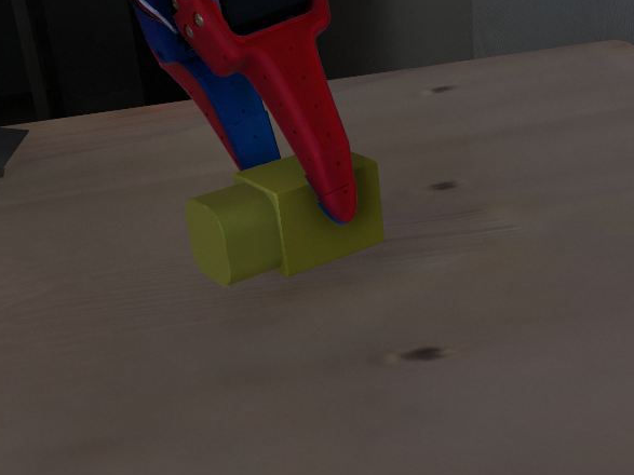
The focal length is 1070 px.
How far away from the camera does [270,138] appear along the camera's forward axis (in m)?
0.39

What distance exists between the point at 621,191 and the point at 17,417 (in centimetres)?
28.2

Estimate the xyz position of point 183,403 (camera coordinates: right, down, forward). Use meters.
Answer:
(-0.046, 0.057, 0.368)

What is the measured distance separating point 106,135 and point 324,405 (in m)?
0.31

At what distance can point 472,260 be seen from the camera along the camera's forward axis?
1.446 feet

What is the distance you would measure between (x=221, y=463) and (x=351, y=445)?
0.04 m

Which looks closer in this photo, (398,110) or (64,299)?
(64,299)

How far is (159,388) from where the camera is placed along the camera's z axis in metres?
0.38

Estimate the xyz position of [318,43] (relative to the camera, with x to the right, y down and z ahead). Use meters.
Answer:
(0.002, -0.401, 2.203)

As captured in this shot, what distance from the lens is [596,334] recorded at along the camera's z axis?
1.253 ft

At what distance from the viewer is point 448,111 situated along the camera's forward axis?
23.73 inches

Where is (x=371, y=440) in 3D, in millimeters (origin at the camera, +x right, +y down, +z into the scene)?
(17, 65, 339)

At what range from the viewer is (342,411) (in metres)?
0.35

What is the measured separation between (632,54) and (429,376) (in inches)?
14.64

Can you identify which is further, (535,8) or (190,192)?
(535,8)

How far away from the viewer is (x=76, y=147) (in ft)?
2.00

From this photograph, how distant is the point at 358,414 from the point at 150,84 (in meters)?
1.30

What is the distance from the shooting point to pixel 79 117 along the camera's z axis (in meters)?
0.66

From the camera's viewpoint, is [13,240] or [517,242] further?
[13,240]

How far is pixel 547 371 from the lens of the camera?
36.4 centimetres

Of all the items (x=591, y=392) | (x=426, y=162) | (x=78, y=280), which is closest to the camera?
(x=591, y=392)

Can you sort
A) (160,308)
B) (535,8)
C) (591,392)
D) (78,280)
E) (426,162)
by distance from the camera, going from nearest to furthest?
(591,392)
(160,308)
(78,280)
(426,162)
(535,8)

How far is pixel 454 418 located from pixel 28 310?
190mm
